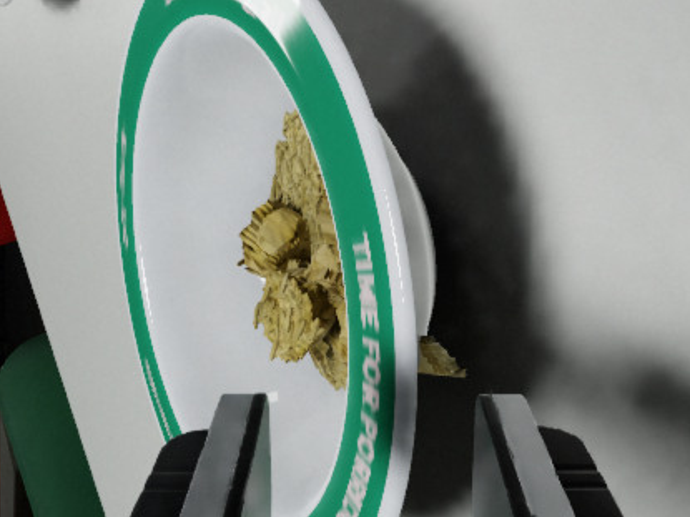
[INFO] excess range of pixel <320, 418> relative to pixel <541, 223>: 6.1 cm
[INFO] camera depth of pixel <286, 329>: 19.7 cm
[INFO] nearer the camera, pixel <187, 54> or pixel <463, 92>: Pixel <463, 92>
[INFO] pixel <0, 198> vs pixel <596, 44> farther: Pixel <0, 198>
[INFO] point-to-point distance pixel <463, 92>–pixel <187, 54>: 7.8 cm
